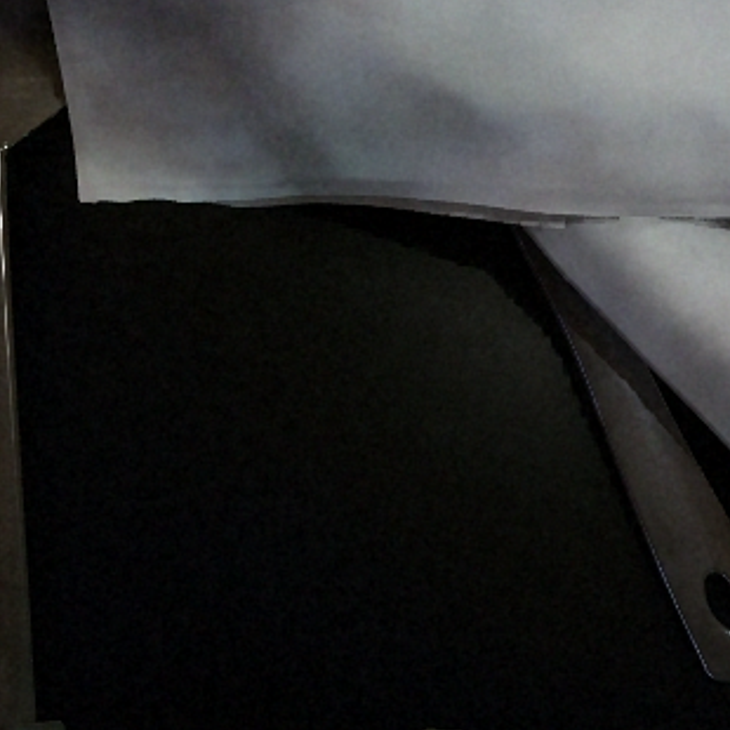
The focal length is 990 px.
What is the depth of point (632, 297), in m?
0.20
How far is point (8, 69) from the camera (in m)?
0.22
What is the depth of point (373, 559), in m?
0.22
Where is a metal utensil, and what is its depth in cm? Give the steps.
Pixel: (677, 531)
Opposite edges: (612, 458), (677, 425)
Span in pixels = sqrt((677 - 612)**2 + (458 - 425)**2) = 73 px
Actual span ~ 1.6 cm
Distance = focal length * actual span / span in pixels = 990 * 1.6 / 73 = 21.7 cm
